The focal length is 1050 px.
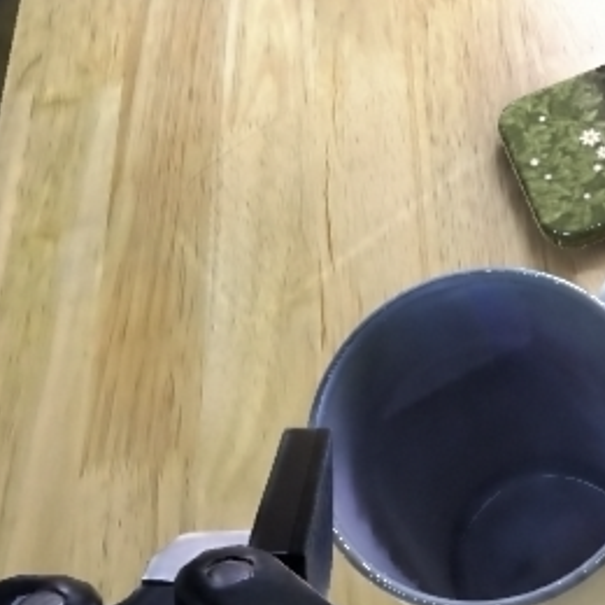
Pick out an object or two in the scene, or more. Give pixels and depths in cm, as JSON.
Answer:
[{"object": "white mug", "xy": [541, 547], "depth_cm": 34.0}]

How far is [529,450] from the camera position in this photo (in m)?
0.345

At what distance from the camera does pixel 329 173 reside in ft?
1.494

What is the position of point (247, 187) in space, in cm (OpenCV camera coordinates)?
(-2.4, -5.2, 46.8)

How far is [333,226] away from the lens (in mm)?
441

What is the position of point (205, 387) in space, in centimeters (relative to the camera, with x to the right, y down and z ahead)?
(-3.8, 3.3, 42.6)

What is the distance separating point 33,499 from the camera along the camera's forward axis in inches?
16.90

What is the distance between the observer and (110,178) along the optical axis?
49.9 centimetres

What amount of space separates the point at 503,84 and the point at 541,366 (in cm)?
19.3

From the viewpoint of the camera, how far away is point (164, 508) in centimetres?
40.7

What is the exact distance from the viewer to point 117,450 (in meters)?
0.426

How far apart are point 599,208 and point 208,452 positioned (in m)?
0.177

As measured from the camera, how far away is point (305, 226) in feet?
1.464
